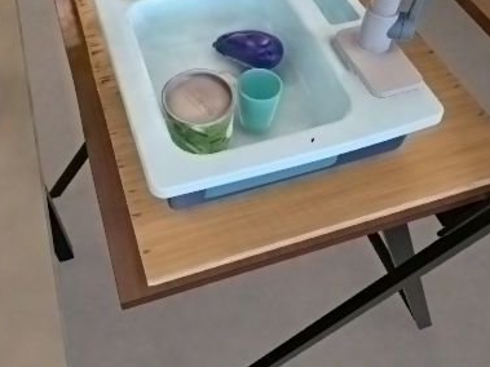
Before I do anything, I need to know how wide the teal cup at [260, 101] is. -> 3.4 centimeters.
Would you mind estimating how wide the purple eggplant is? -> 3.8 centimeters.
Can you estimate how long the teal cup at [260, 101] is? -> 6.0 centimeters.
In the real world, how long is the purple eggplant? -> 7.2 centimeters.
